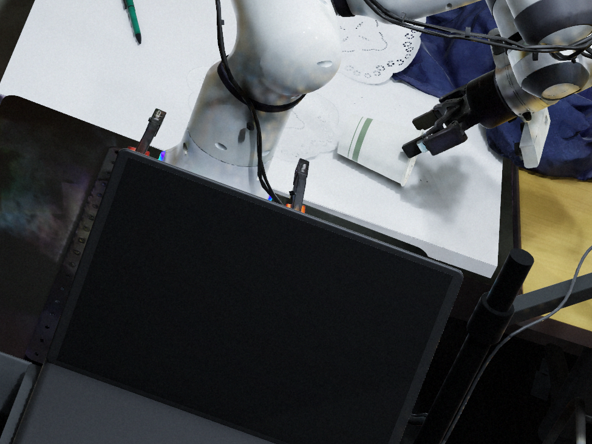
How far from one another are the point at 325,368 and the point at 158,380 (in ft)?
0.557

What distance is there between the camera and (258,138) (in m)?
2.470

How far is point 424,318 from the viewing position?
84.83 inches

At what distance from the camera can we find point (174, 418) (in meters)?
2.158

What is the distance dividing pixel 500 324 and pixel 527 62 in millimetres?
661

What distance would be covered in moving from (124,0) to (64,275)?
33.28 inches

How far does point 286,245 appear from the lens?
2.140 metres

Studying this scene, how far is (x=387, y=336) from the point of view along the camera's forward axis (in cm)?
215.8

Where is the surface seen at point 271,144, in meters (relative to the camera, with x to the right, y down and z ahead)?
(-0.029, -0.092, 2.515)

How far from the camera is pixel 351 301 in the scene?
2151 mm

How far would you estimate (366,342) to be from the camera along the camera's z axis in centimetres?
215.9

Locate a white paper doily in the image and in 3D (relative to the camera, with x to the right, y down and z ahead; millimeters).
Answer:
(309, 114), at (20, -162, 3208)

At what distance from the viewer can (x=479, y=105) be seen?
301.9 centimetres

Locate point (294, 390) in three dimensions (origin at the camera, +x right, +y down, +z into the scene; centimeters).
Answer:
(-0.1, 17.2, 216.8)

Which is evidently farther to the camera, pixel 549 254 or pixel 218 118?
pixel 549 254

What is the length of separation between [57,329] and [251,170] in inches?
17.65

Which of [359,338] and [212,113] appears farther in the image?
[212,113]

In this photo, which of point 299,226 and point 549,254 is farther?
point 549,254

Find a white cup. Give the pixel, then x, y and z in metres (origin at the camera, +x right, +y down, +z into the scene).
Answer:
(359, 135), at (0.093, -0.126, 3.108)
